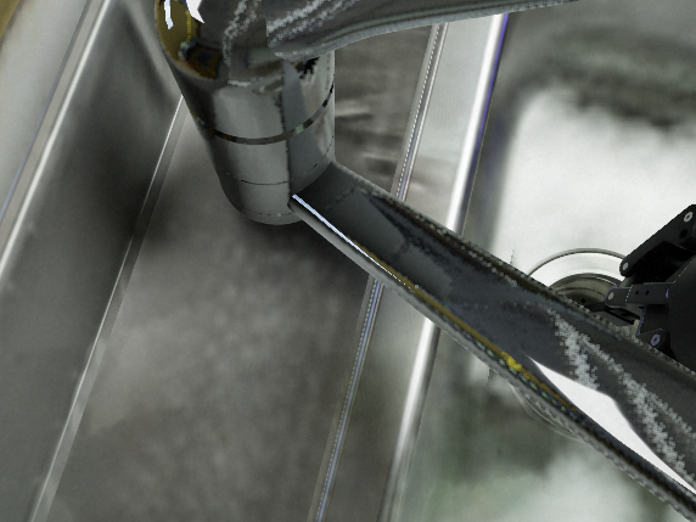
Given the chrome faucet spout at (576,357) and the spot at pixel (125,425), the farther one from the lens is the spot at pixel (125,425).
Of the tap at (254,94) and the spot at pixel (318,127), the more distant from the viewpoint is the spot at pixel (318,127).
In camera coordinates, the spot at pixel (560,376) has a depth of 14.2 centimeters.
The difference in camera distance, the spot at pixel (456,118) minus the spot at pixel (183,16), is 10.3 centimeters.
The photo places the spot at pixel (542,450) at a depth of 35.8 centimeters.
